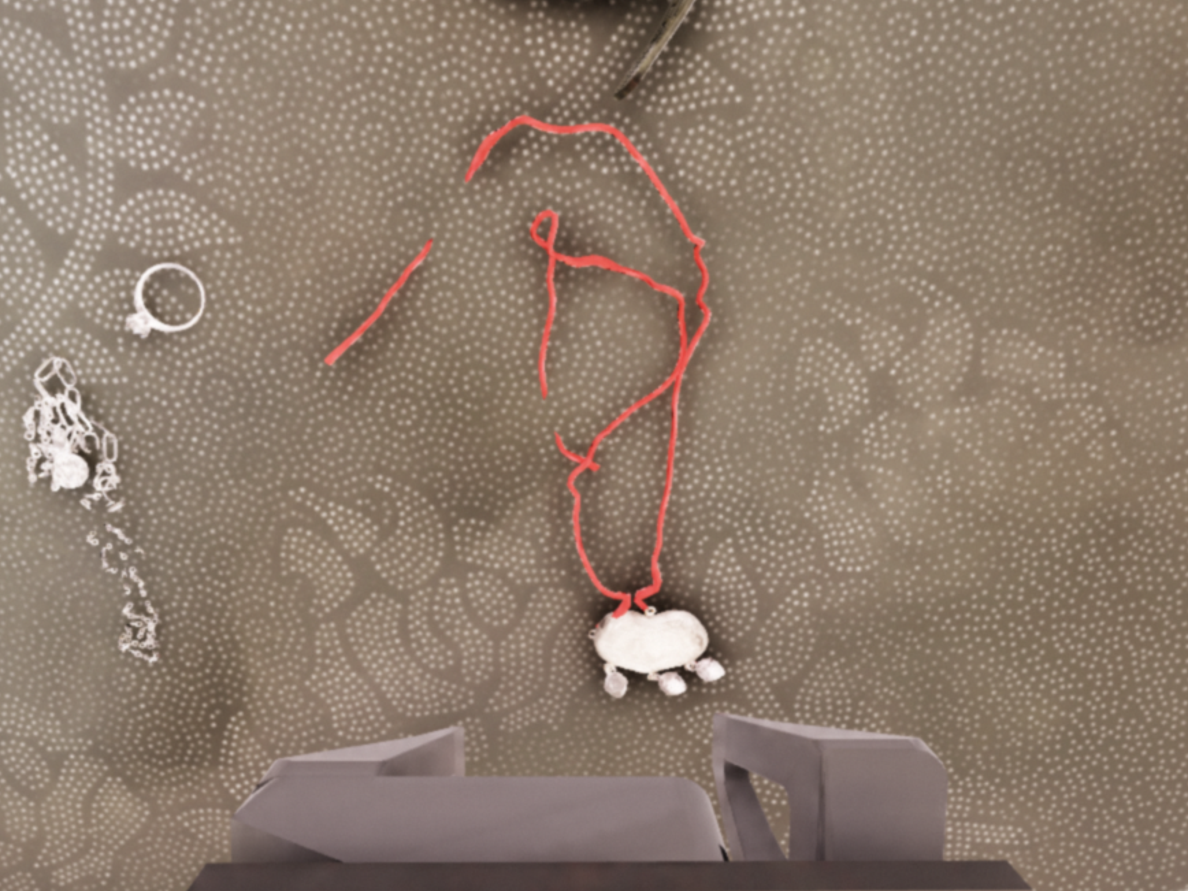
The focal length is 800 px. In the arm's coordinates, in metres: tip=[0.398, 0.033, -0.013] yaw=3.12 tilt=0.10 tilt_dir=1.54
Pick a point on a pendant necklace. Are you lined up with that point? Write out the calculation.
Pendant necklace: pixel (633, 639)
Spot straight below the gripper: (584, 642)
Error right in the image: about 0.015 m
Error up in the image: about 0.005 m
Image right, in the arm's axes = (cos(yaw), sin(yaw)) = (cos(3.12), sin(3.12)) = (-1.000, 0.022)
Image up, in the arm's axes = (-sin(yaw), cos(yaw)) = (-0.022, -1.000)
Move = error right * image right + error up * image up = 0.015 * (-1.000, 0.022) + 0.005 * (-0.022, -1.000) = (-0.015, -0.005) m
New position = tip + move = (0.398, 0.033) + (-0.015, -0.005) = (0.383, 0.028) m
Distance to move = sqrt((-0.015)^2 + (-0.005)^2) = 0.016 m
Lined up (within 0.02 m)? 0.016 < 0.02, so yes
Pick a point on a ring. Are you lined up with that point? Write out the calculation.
Ring: pixel (141, 320)
Spot straight below the gripper: (584, 642)
Error right in the image: about -0.128 m
Error up in the image: about 0.102 m
Image right, in the arm's axes = (cos(yaw), sin(yaw)) = (cos(3.12), sin(3.12)) = (-1.000, 0.022)
Image up, in the arm's axes = (-sin(yaw), cos(yaw)) = (-0.022, -1.000)
Move = error right * image right + error up * image up = -0.128 * (-1.000, 0.022) + 0.102 * (-0.022, -1.000) = (0.126, -0.105) m
New position = tip + move = (0.398, 0.033) + (0.126, -0.105) = (0.524, -0.072) m
Distance to move = sqrt(0.126^2 + (-0.105)^2) = 0.164 m
Lined up (within 0.02 m)? 0.164 >= 0.02, so no
